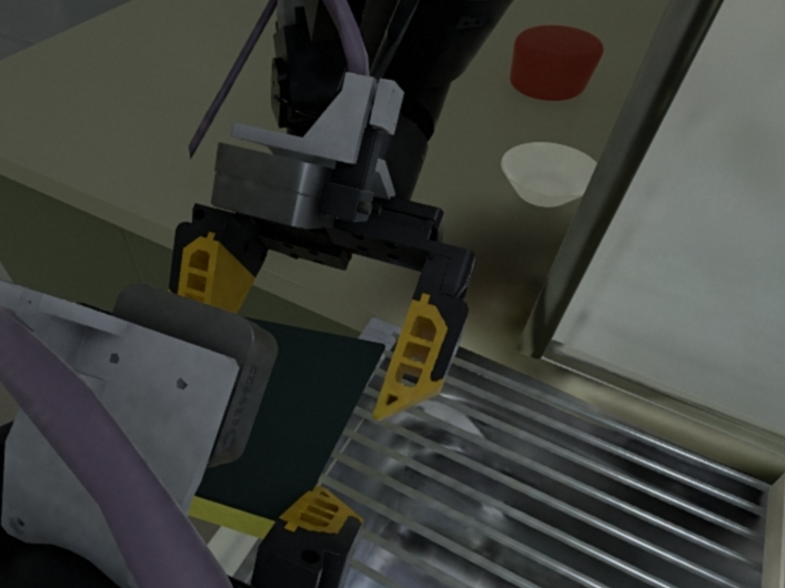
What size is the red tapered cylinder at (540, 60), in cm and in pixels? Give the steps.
Real size ≈ 10.1 cm
Endpoints: (511, 57), (596, 68)
Size in the image = sqrt((596 - 511)^2 + (68 - 57)^2) = 86 px
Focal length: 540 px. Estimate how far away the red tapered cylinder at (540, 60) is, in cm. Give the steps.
Depth = focal length * real size / size in the image = 540 * 10.1 / 86 = 63.4 cm
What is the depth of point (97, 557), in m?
0.142
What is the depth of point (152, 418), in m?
0.131
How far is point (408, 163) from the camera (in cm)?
26.8
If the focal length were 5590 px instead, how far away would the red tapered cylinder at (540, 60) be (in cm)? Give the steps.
Depth = focal length * real size / size in the image = 5590 * 10.1 / 86 = 656.5 cm
